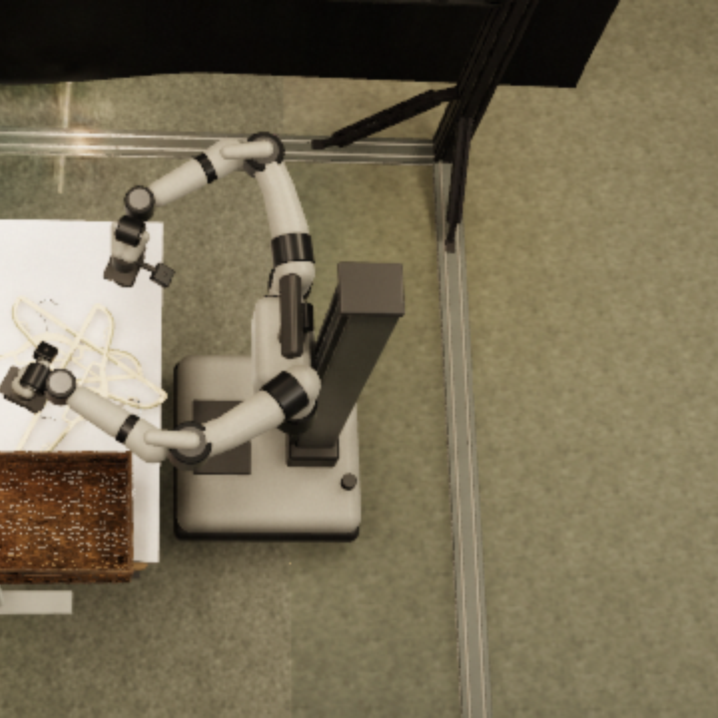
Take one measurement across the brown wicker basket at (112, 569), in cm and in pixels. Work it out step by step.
Physical span: about 28.6 cm
Opposite edges: (39, 450), (39, 584)
Span in the image = 584 - 450 = 134 px
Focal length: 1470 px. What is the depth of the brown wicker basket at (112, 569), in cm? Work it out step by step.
Depth = focal length * physical span / span in the image = 1470 * 28.6 / 134 = 313.7 cm
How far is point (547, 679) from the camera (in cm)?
387.6
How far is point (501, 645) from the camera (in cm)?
389.6
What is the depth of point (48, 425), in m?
3.324
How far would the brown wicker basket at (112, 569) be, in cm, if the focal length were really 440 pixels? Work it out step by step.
Depth = focal length * physical span / span in the image = 440 * 28.6 / 134 = 93.9 cm
